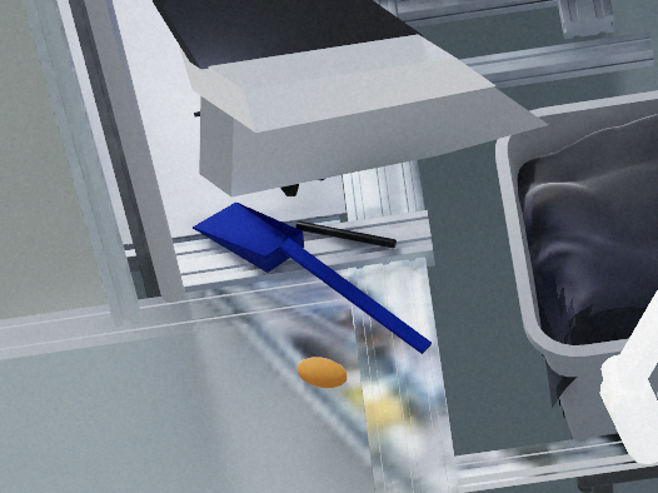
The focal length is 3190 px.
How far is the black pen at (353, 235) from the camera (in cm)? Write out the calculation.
Real size ≈ 12.0 cm
Endpoints: (296, 225), (396, 244)
Size in the image = √((396 - 296)² + (244 - 225)²) = 102 px
Distance = focal length × real size / size in the image = 3190 × 12.0 / 102 = 375.3 cm
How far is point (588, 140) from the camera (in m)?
3.74
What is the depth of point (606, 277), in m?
3.56
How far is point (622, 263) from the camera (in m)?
3.57
